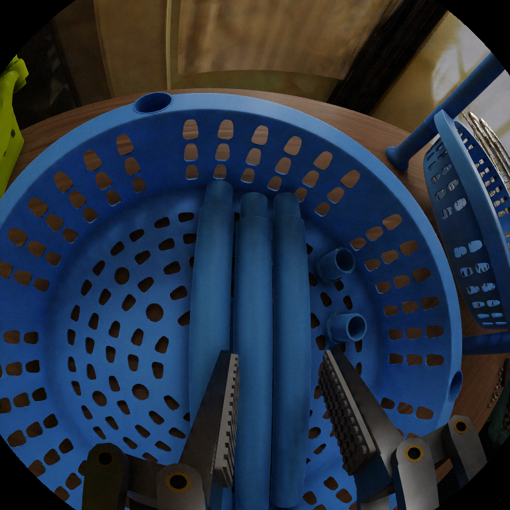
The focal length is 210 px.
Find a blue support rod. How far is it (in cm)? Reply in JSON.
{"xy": [200, 358], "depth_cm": 9.3}
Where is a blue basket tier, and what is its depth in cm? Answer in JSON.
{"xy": [161, 134], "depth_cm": 9.3}
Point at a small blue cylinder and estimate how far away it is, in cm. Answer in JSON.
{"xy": [354, 323], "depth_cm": 12.4}
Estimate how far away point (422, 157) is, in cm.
25.6
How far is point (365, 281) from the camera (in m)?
0.147
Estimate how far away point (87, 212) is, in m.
0.122
